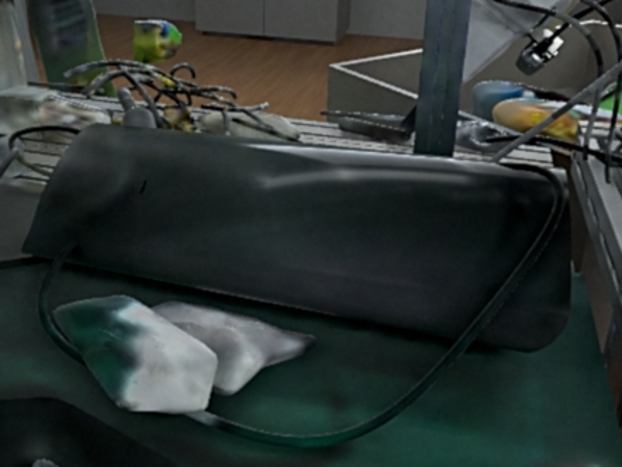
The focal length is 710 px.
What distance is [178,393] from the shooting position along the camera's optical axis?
1.208ft

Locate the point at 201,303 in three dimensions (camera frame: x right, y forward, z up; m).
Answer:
(-0.073, 0.478, -0.046)

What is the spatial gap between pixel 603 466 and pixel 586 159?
1.085 feet

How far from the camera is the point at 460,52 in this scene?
18.94 inches

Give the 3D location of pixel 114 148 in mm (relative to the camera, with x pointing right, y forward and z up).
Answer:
(-136, 483, 59)

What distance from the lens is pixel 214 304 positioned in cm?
47.7

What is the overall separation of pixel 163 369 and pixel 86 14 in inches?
34.93

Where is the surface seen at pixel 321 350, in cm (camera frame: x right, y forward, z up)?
(0.6, 43.8, -7.1)

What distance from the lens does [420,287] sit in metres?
0.408

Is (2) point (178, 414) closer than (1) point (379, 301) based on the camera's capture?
Yes

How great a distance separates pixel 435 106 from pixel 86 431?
0.318 metres

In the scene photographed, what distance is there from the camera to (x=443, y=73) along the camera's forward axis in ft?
1.638

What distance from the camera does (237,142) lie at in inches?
19.24

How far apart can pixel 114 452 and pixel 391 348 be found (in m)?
0.176

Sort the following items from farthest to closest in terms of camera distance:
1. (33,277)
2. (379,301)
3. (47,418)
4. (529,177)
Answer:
1. (33,277)
2. (529,177)
3. (379,301)
4. (47,418)

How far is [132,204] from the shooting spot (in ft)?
1.485

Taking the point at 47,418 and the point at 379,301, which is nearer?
the point at 47,418

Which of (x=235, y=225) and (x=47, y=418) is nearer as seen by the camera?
(x=47, y=418)

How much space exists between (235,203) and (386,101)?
0.631m

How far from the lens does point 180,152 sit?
1.568 ft

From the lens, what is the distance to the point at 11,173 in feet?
2.163

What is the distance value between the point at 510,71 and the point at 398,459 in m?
1.162

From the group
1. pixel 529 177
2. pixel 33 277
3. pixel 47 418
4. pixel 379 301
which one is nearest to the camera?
pixel 47 418
